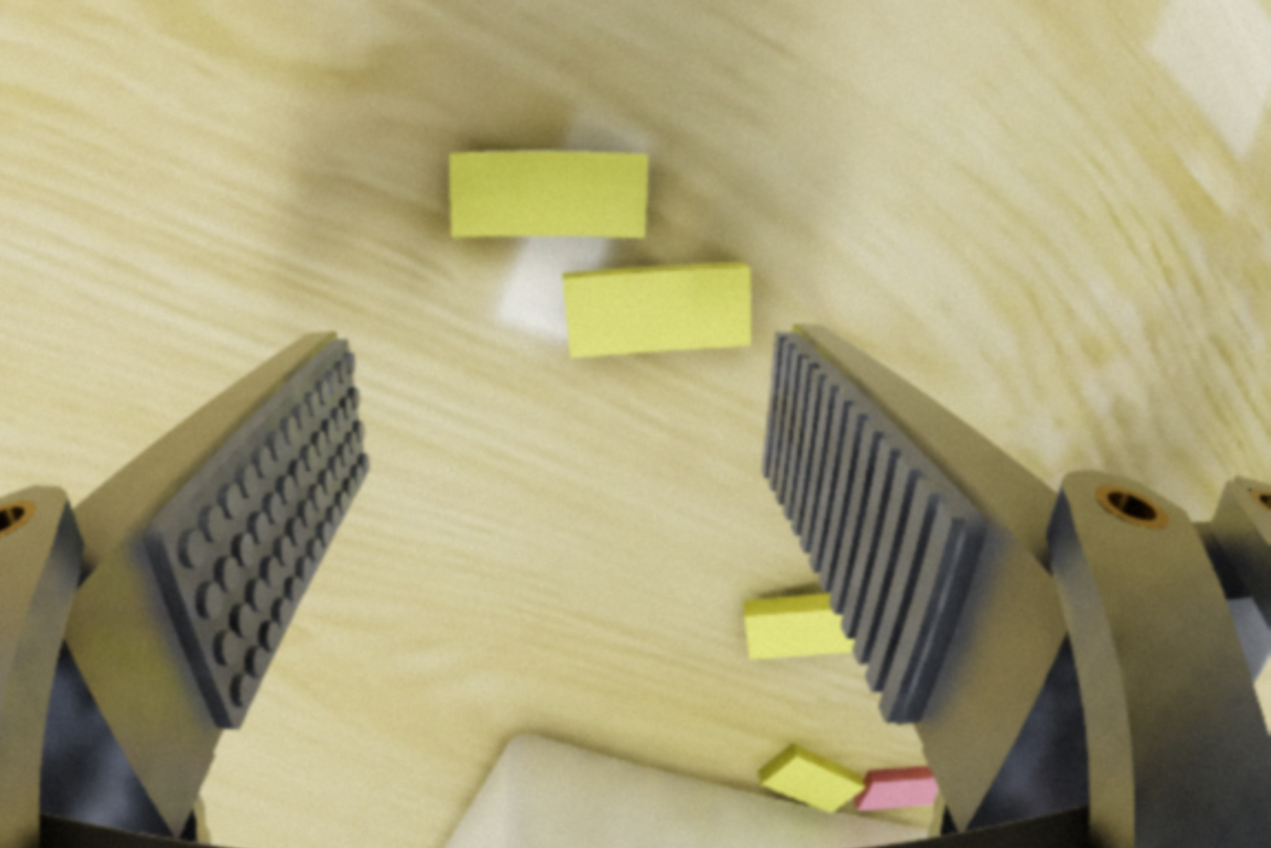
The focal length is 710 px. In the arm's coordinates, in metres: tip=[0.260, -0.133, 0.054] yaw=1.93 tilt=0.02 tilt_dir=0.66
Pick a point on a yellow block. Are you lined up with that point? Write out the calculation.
Yellow block: pixel (560, 194)
Going straight down, the gripper lands at: (563, 289)
Error right in the picture ~ -0.001 m
Error up in the picture ~ 0.023 m
Picture right, in the arm's axes = (cos(yaw), sin(yaw)) = (cos(1.93), sin(1.93)) = (-0.352, 0.936)
Picture up, in the arm's axes = (-sin(yaw), cos(yaw)) = (-0.936, -0.352)
Move = error right * picture right + error up * picture up = -0.001 * (-0.352, 0.936) + 0.023 * (-0.936, -0.352) = (-0.021, -0.009) m
Goal = tip + move = (0.260, -0.133) + (-0.021, -0.009) = (0.239, -0.142) m
Length of the move = sqrt((-0.021)**2 + (-0.009)**2) = 0.023 m
Lined up (within 0.02 m)? 0.023 >= 0.02, so no
